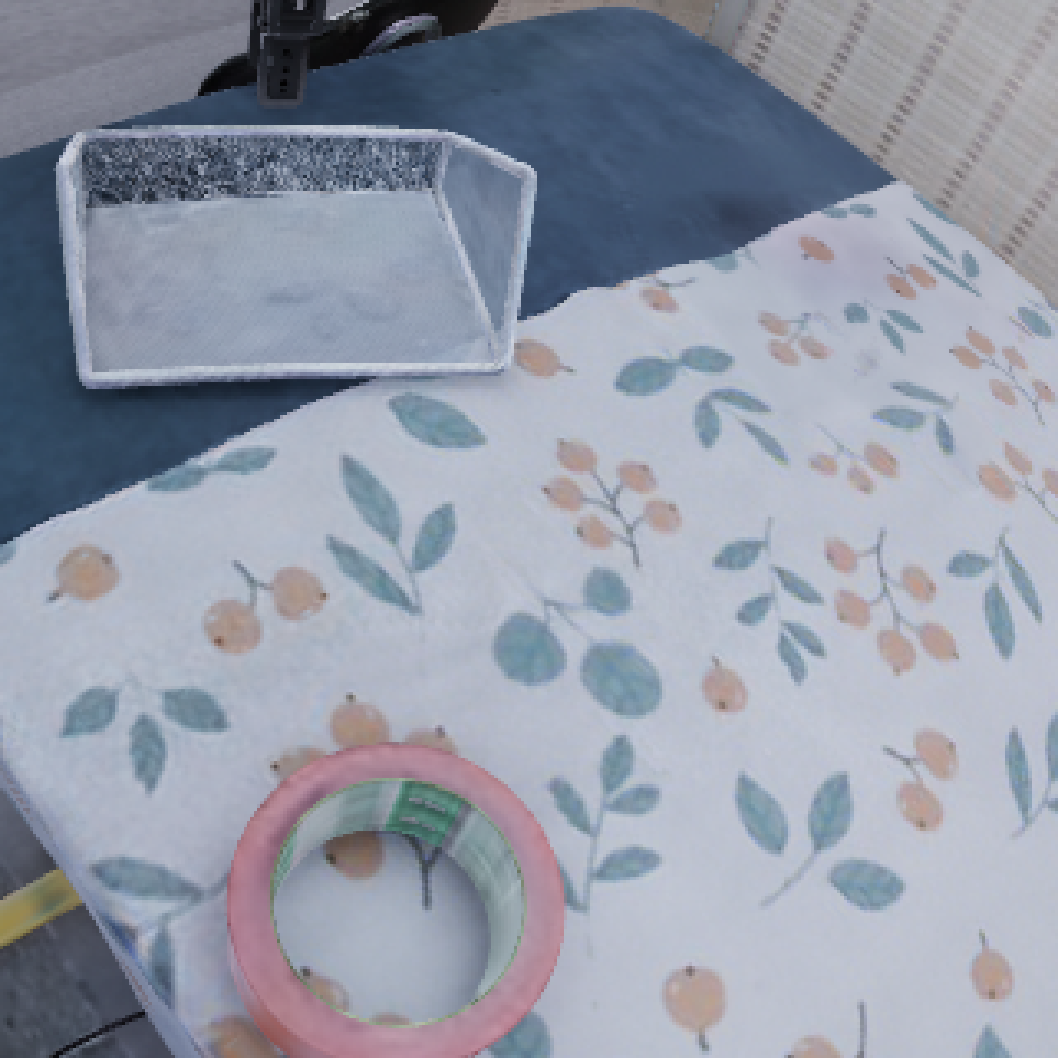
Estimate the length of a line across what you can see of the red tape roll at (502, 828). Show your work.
Actual span: about 10.0 cm
Opposite edges: (227, 914), (562, 914)
Span in the image = 562 - 227 = 335 px
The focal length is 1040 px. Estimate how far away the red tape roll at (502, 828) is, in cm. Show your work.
Depth = focal length * actual span / span in the image = 1040 * 10.0 / 335 = 31.0 cm
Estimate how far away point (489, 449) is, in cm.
46.2
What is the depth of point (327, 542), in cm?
41.8
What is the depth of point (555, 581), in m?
0.429
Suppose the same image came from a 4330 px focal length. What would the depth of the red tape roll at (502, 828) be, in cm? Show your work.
Depth = focal length * actual span / span in the image = 4330 * 10.0 / 335 = 129.3 cm
